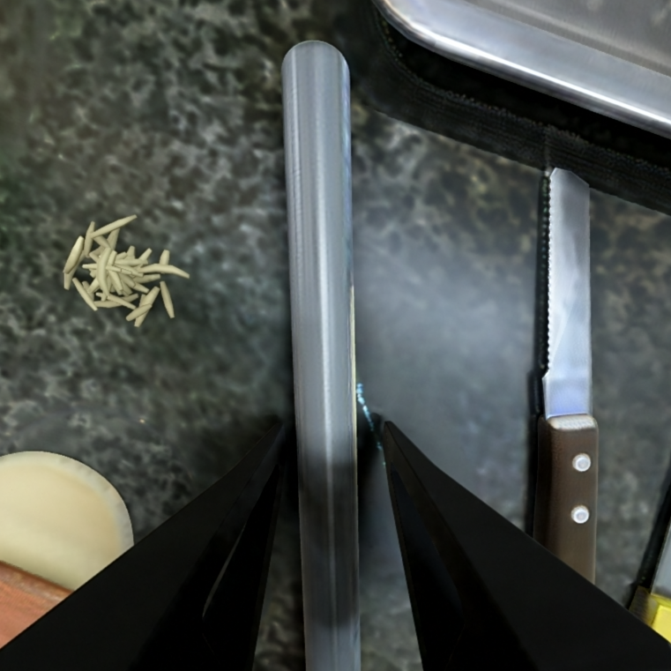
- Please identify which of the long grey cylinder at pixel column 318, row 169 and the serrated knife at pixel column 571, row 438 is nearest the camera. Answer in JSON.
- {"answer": "long grey cylinder"}
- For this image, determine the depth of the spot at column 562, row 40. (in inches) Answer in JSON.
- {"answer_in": 2.9}
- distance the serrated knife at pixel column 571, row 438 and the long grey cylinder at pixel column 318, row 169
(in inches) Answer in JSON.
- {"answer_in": 5.4}
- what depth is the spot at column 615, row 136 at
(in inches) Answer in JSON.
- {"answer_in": 4.0}
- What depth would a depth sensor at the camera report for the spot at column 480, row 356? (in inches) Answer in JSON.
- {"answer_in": 4.3}
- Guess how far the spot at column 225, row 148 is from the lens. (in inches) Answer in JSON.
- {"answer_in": 4.0}
